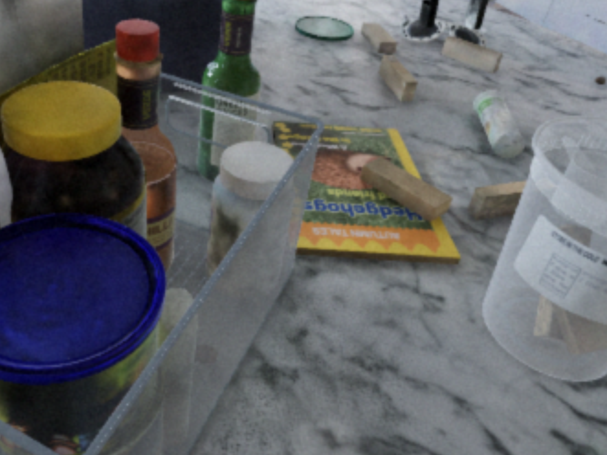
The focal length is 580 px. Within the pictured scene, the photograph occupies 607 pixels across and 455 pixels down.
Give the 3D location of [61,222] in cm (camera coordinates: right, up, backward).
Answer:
(-11.1, 0.2, -24.9)

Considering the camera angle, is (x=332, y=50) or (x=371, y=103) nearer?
(x=371, y=103)

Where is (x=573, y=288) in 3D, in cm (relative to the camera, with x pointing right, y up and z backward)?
(14.8, -3.3, -35.8)

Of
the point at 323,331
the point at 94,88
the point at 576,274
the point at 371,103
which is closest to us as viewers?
the point at 94,88

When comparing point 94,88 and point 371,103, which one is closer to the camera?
point 94,88

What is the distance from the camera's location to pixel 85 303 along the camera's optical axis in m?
0.219

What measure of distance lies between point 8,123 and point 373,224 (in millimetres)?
310

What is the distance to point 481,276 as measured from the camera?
47.2cm

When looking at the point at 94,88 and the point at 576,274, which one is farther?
the point at 576,274

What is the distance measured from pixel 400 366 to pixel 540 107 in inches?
18.31

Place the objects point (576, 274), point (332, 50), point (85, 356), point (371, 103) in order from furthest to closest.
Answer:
point (332, 50) > point (371, 103) > point (576, 274) > point (85, 356)

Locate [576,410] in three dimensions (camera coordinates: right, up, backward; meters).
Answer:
(0.160, -0.108, -0.391)

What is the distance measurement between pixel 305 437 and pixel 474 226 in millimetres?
260

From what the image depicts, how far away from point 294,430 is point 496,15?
33.99 inches

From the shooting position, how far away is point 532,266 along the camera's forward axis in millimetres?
373

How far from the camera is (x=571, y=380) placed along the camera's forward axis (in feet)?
1.341

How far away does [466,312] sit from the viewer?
1.438ft

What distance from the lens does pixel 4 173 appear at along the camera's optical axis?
0.785 feet

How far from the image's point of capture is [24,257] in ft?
0.757

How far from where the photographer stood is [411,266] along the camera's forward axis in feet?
1.528

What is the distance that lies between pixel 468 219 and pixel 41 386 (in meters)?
0.408

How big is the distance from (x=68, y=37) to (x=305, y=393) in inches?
10.01

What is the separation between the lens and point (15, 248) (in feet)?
0.766
